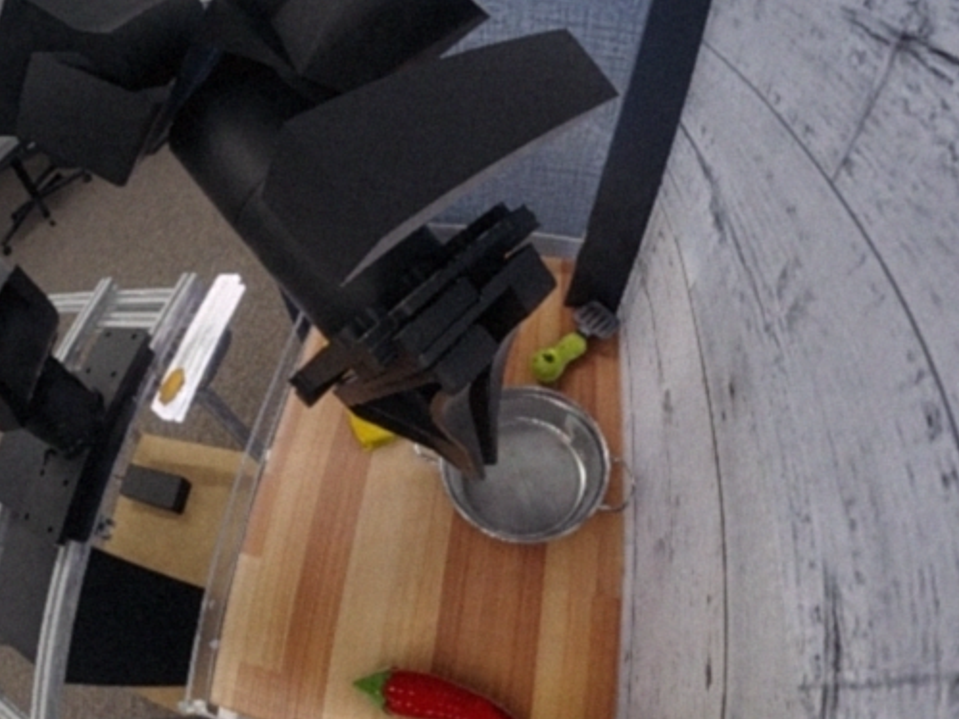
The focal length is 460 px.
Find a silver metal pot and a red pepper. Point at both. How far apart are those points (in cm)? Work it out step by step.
Silver metal pot: pixel (560, 496), depth ≈ 28.3 cm
Red pepper: pixel (408, 698), depth ≈ 20.1 cm
Difference in the image plane ≈ 12.7 cm
Depth difference = 28.3 - 20.1 = 8.2 cm
Total distance = √(difference in the image plane² + depth difference²) = √(12.7² + 8.2²) = 15.1 cm
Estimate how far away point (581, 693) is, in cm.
22.7
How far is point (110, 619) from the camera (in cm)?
35.1
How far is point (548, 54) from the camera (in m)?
0.087
